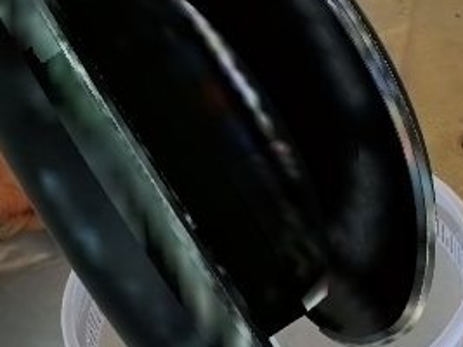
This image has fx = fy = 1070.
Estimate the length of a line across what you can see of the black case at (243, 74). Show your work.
Real span ≈ 9.7 cm
Edges: (35, 209), (357, 1)
Span in pixels = √((357 - 35)² + (209 - 1)²) = 383 px
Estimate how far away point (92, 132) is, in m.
0.24
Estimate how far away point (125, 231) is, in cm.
24.3
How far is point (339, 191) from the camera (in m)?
0.33
